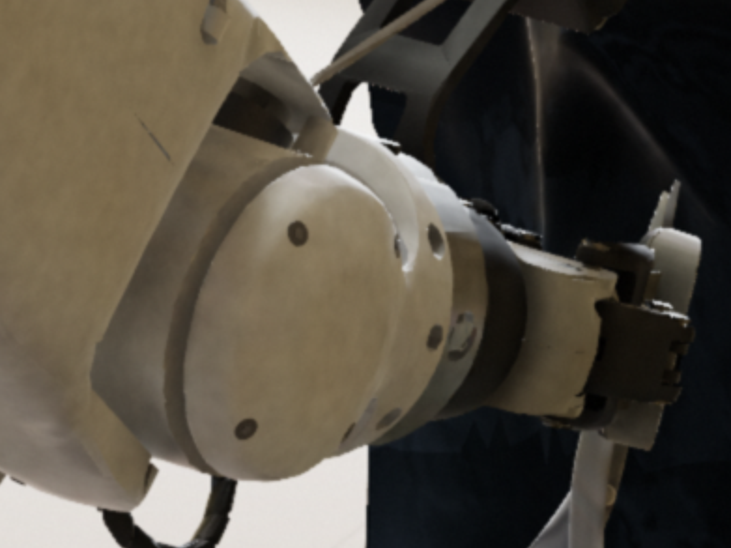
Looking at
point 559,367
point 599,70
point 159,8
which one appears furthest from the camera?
point 599,70

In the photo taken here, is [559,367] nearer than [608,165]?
Yes

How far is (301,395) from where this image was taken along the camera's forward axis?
2.971ft

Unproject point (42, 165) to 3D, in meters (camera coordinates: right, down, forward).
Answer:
(-0.064, -0.021, 0.820)

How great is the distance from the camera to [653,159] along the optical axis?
4.540 ft

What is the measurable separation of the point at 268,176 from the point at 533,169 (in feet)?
1.79

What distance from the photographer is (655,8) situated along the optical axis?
1348 millimetres

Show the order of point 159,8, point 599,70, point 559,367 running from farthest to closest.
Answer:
point 599,70 > point 559,367 > point 159,8

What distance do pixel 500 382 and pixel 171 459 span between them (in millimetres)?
145

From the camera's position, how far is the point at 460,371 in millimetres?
1000

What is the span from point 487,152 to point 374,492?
0.13 meters

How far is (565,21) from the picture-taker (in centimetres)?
105.6

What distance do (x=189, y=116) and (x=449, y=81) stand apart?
0.18 metres

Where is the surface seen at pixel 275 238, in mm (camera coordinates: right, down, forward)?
(-19, -8, 893)

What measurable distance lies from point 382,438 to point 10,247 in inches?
7.99

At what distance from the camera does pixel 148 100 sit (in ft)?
2.77

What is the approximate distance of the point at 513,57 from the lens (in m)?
1.44

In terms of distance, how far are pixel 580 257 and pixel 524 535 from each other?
1.280ft

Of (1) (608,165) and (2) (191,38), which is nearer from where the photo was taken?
(2) (191,38)

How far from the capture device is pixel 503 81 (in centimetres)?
144.7

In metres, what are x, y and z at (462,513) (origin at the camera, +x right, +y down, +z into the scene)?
(0.034, 0.084, 1.450)

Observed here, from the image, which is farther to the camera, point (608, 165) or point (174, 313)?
point (608, 165)

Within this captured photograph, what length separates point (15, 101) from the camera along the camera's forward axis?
807 millimetres
